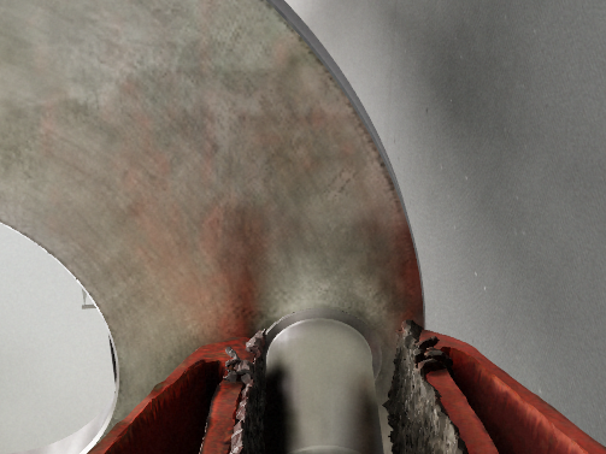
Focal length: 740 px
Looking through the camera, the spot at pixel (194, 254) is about 0.095 meters away.
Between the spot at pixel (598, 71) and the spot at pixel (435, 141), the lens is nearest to the spot at pixel (598, 71).
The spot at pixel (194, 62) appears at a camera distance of 0.083 meters.
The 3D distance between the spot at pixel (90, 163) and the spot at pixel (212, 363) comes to 0.028 meters.
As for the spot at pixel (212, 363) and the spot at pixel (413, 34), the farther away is the spot at pixel (413, 34).
